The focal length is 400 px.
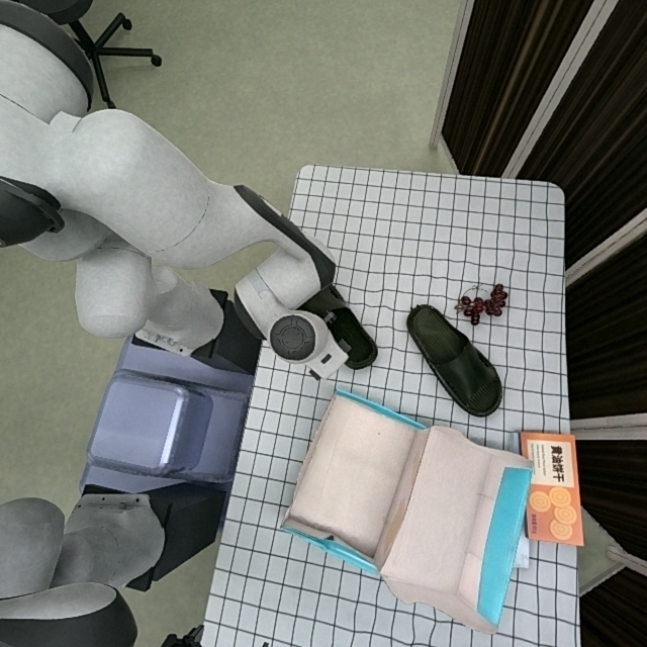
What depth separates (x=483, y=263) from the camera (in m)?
0.976

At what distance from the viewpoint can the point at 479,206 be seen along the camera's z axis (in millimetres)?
1020

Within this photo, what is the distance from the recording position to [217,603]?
0.826 m

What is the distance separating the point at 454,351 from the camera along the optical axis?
0.911 meters

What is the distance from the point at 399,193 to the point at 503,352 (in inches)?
18.84

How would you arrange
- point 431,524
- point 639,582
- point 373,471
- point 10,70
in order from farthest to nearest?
1. point 639,582
2. point 373,471
3. point 431,524
4. point 10,70

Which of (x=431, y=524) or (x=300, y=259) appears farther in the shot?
(x=431, y=524)

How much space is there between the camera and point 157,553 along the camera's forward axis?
838 mm

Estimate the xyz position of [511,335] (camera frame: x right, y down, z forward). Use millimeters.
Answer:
(431, 27, 922)

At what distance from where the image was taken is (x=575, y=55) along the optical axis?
0.951m

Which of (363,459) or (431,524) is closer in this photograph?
(431,524)

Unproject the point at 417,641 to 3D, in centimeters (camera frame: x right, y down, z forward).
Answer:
(18.0, 61.4, 77.3)

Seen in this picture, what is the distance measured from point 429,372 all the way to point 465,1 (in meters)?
1.230

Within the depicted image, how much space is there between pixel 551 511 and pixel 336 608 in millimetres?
467

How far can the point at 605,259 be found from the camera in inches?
41.41

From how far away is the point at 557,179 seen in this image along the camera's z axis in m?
1.157

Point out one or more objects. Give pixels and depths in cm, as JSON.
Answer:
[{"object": "dark green slipper", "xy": [423, 320], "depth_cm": 93.0}, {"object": "shoe box", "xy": [379, 476], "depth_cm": 86.2}]

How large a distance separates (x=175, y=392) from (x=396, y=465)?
526mm
